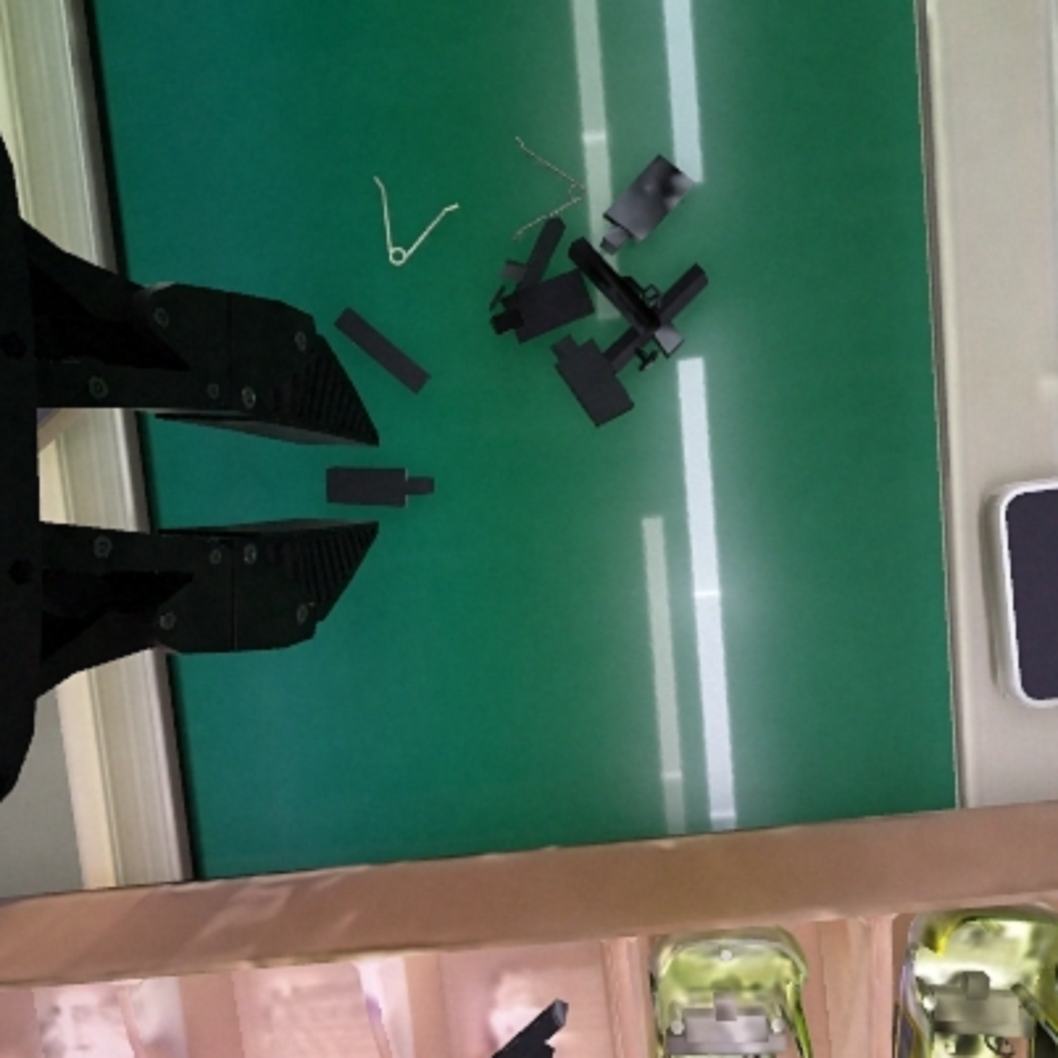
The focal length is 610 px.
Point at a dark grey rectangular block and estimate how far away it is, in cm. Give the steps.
Position in the image: (393, 482)
Edges: (326, 484), (434, 489)
Size in the image = sqrt((434 - 326)^2 + (489 - 484)^2) = 108 px
Actual size ≈ 4.1 cm
Distance from the camera = focal length * actual size / size in the image = 610 * 4.1 / 108 = 23.2 cm
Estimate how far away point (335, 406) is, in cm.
16.9
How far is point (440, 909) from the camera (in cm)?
20.0
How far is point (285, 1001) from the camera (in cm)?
23.3
